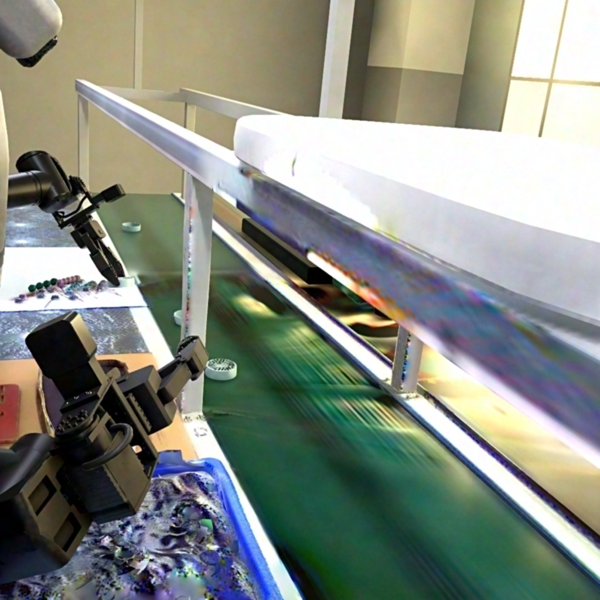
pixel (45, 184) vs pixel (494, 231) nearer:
Pixel (494, 231)
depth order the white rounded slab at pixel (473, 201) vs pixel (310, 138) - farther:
Pixel (310, 138)
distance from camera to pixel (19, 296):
1719 mm
